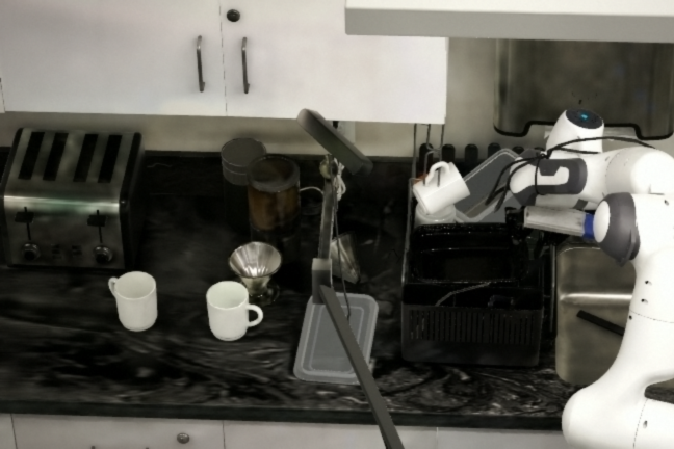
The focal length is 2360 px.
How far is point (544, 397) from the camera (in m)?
4.377
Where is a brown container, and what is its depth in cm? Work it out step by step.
Position in the image: (277, 228)
Edge pixels: (248, 210), (300, 208)
Size in the image = sqrt((300 - 248)^2 + (210 - 208)^2) = 52 px
Physical size ≈ 10.1 cm
Depth = focal length * physical size / size in the image = 2360 * 10.1 / 52 = 458.4 cm
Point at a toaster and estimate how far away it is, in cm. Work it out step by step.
Position in the image: (58, 179)
Edge pixels: (71, 270), (77, 130)
Size in the image = sqrt((77 - 71)^2 + (270 - 130)^2) = 140 px
Physical size ≈ 27.8 cm
Depth = focal length * physical size / size in the image = 2360 * 27.8 / 140 = 468.6 cm
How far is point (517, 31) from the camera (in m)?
2.873
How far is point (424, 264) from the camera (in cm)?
446.5
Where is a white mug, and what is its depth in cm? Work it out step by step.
Position in the image: (224, 301)
Edge pixels: (211, 285), (245, 333)
Size in the image = sqrt((245 - 211)^2 + (333 - 285)^2) = 59 px
Physical size ≈ 11.1 cm
Depth = focal length * physical size / size in the image = 2360 * 11.1 / 59 = 444.0 cm
